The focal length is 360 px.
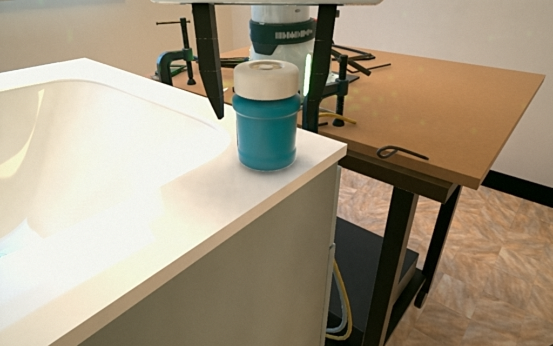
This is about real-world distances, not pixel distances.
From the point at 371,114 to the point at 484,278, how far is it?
1040 millimetres

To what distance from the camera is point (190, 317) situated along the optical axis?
0.284 metres

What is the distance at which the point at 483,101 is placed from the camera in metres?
0.700

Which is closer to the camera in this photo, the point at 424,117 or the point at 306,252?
the point at 306,252

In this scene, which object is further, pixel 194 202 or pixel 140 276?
pixel 194 202

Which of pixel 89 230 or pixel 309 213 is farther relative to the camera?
pixel 309 213

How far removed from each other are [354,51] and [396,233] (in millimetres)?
615

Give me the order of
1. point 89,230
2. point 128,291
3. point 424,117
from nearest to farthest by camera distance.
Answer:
1. point 128,291
2. point 89,230
3. point 424,117

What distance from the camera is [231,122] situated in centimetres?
44.9

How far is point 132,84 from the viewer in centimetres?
58.5

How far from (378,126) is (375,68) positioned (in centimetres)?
34.3

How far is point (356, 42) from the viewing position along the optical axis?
204.0 centimetres

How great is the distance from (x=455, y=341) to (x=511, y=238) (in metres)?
0.653

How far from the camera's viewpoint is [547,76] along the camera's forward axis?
1.550m

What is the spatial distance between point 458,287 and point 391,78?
875 millimetres

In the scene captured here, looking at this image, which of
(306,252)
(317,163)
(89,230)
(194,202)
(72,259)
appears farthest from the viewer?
(306,252)

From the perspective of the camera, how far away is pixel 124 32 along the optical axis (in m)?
2.010

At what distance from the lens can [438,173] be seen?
497 mm

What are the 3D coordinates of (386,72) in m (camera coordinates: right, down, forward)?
(0.268, -0.244, 0.881)

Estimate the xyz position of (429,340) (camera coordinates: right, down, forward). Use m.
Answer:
(0.472, 0.517, 1.125)

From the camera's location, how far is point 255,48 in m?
0.683

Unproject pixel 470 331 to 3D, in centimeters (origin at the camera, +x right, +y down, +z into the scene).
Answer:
(61.5, 50.2, 115.2)

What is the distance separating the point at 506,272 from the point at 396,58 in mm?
952
